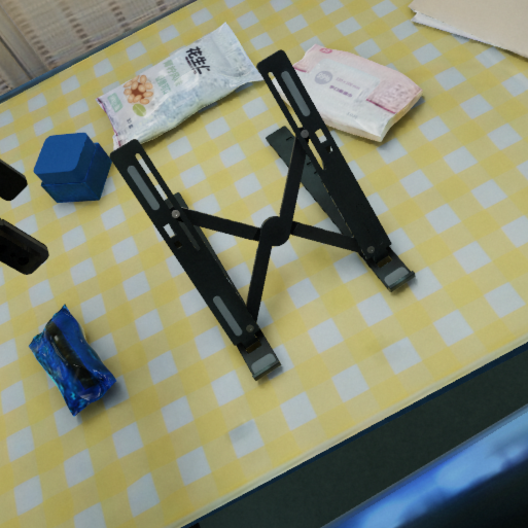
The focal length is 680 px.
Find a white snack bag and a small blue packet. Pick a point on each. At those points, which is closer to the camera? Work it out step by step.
White snack bag: pixel (215, 75), depth ≈ 86.0 cm
Small blue packet: pixel (60, 349), depth ≈ 69.1 cm
Depths: 69.1 < 86.0
Answer: small blue packet
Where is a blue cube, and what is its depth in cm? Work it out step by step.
Pixel: (78, 176)
Opposite edges: (61, 202), (83, 132)
Apparent size = √((83 − 61)² + (202 − 132)²) = 73 px
True size ≈ 9.4 cm
Depth = focal length × true size ÷ apparent size = 680 × 9.4 ÷ 73 = 87.6 cm
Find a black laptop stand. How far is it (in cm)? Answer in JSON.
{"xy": [241, 322], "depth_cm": 65.0}
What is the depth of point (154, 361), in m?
0.695
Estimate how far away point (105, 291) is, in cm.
76.1
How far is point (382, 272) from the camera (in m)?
0.672
